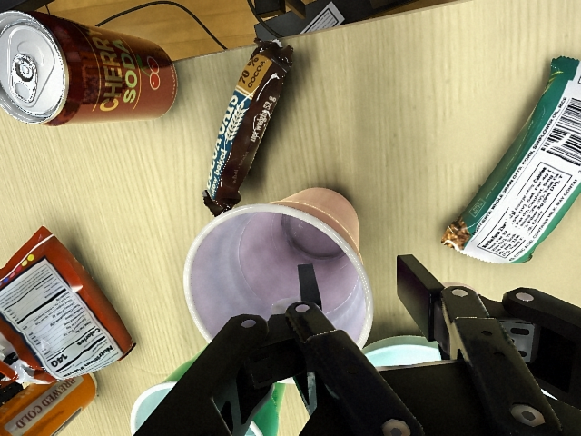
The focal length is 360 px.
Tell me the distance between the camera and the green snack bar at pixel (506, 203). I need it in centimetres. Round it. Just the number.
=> 22
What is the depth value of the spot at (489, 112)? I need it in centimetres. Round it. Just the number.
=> 23
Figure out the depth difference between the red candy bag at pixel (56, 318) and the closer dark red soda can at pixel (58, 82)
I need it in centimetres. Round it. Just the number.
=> 14
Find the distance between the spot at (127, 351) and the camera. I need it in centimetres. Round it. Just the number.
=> 36
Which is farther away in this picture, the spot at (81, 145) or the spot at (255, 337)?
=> spot at (81, 145)
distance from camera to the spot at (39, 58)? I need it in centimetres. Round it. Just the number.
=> 18
